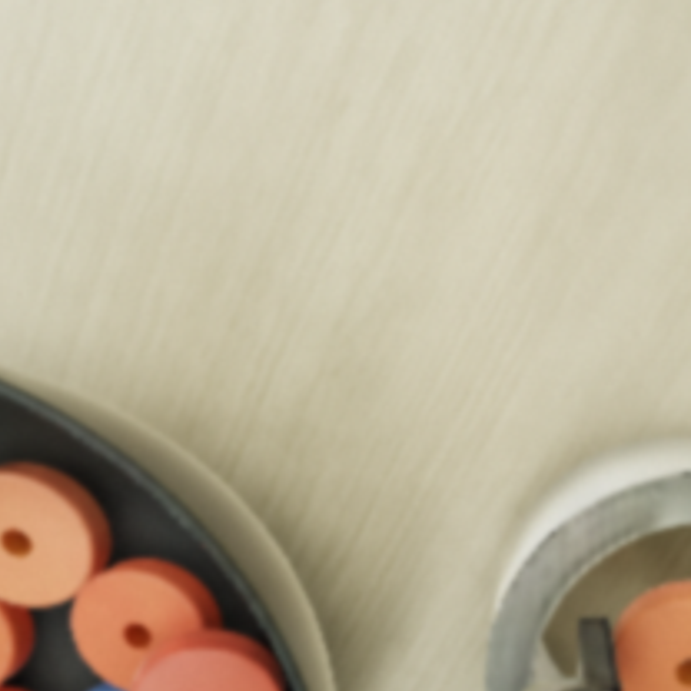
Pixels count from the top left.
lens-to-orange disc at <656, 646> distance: 13.5 centimeters
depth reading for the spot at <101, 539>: 19.9 centimeters
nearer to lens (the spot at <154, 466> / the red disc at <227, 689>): The spot at <154, 466>
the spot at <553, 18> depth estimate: 17.8 centimeters
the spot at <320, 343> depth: 19.4 centimeters
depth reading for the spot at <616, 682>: 11.4 centimeters
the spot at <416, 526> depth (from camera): 18.9 centimeters
